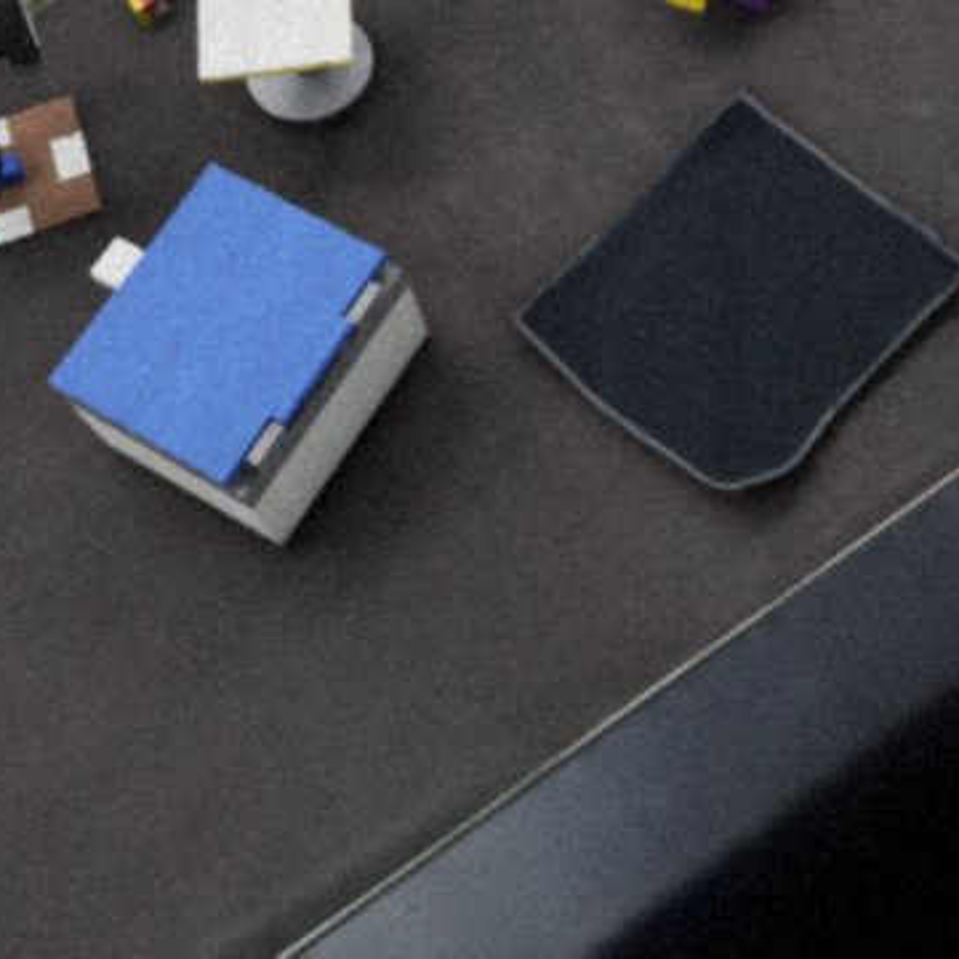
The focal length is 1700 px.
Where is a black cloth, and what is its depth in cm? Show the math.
Position in the image: (784, 313)
Edge pixels: (621, 425), (849, 173)
Apparent size = √((849 - 621)² + (425 - 173)²) = 340 px
True size ≈ 24.5 cm
Depth = focal length × true size / apparent size = 1700 × 24.5 / 340 = 122.5 cm
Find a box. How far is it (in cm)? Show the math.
Position in the image: (219, 318)
Edge pixels: (98, 261), (367, 419)
Apparent size = √((367 - 98)² + (419 - 261)²) = 312 px
True size ≈ 20.2 cm
Depth = focal length × true size / apparent size = 1700 × 20.2 / 312 = 110.1 cm
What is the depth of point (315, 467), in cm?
112.3
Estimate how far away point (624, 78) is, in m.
1.243
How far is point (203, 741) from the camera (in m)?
1.096
